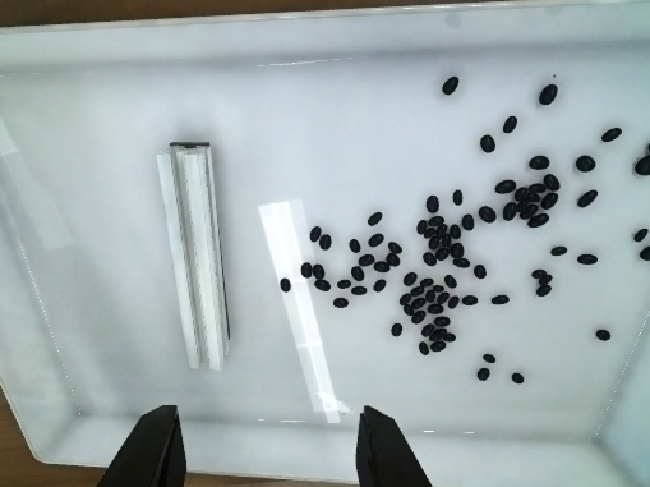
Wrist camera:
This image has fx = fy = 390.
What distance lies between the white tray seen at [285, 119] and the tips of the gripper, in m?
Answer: 0.136 m
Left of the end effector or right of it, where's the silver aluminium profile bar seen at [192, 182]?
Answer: left
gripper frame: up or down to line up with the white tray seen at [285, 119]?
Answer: up
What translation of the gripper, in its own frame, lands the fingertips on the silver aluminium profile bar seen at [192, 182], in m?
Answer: 0.038 m left, then 0.058 m up, then 0.088 m forward
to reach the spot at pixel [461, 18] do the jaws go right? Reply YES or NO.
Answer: YES
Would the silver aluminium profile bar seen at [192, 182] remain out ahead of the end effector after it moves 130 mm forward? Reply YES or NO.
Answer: NO
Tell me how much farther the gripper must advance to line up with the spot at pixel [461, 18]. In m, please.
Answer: 0.077 m
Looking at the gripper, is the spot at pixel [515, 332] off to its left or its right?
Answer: right
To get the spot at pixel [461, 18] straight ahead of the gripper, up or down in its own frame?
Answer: up
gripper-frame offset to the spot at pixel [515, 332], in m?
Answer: 0.135 m right, then 0.033 m down, then 0.096 m forward
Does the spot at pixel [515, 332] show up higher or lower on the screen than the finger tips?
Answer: higher
